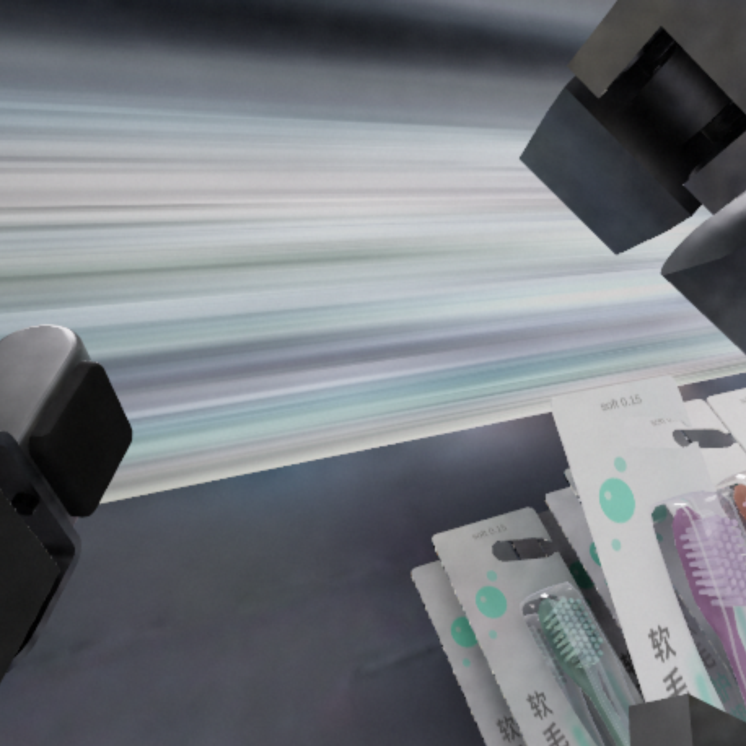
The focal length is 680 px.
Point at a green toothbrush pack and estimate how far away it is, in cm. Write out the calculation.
Pixel: (544, 611)
Edges: (495, 676), (600, 626)
Span in pixels = √((600 - 495)² + (676 - 626)²) = 116 px
Physical span ≈ 4.3 cm
Distance from the camera = focal length · physical span / span in pixels = 680 · 4.3 / 116 = 25.2 cm
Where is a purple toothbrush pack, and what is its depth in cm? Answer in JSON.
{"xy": [662, 520], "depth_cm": 19.3}
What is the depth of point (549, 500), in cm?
29.3
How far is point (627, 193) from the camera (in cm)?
9.1
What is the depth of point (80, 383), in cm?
11.6
